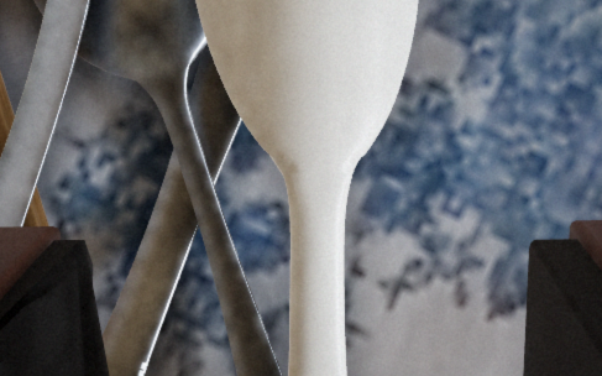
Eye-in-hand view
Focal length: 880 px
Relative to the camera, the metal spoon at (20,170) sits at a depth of 13 cm.
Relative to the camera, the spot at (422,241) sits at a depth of 14 cm.
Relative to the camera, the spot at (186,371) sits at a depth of 14 cm.
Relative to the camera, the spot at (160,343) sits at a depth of 14 cm.
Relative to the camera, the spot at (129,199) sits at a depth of 14 cm.
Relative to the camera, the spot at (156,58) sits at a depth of 13 cm.
